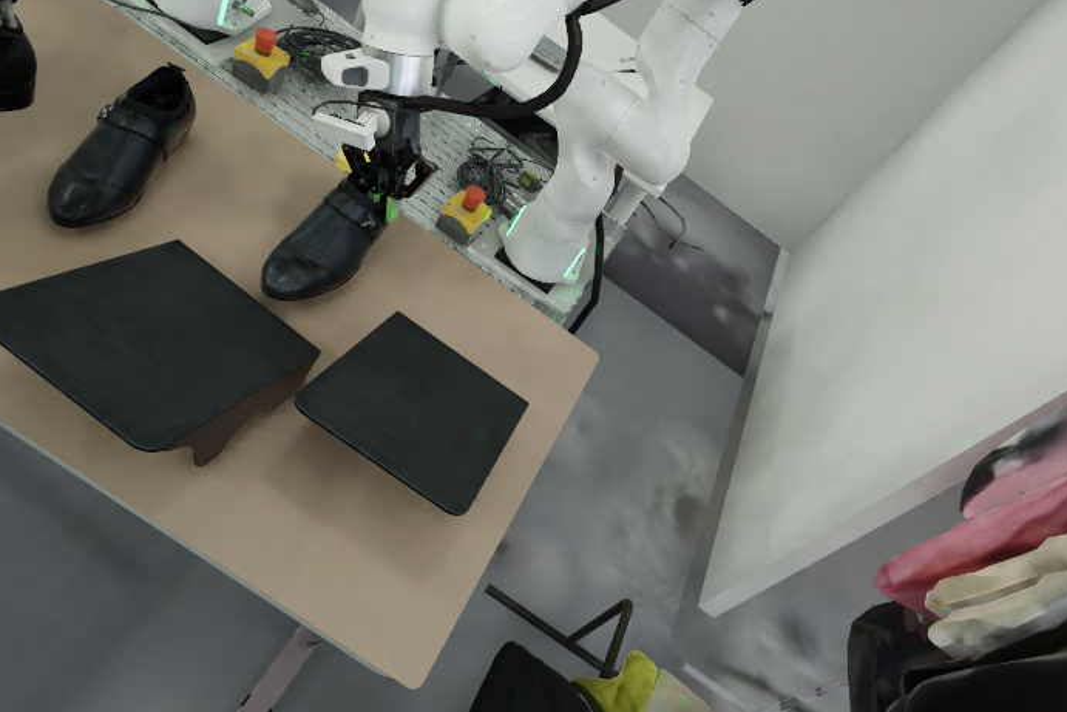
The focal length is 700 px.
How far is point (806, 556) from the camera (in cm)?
179.3
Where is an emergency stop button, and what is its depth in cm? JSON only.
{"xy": [252, 70], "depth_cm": 131.9}
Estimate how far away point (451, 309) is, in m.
1.065
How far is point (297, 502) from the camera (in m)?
0.774
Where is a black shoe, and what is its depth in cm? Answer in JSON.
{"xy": [345, 224], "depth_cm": 92.7}
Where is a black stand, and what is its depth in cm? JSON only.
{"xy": [159, 374], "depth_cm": 67.2}
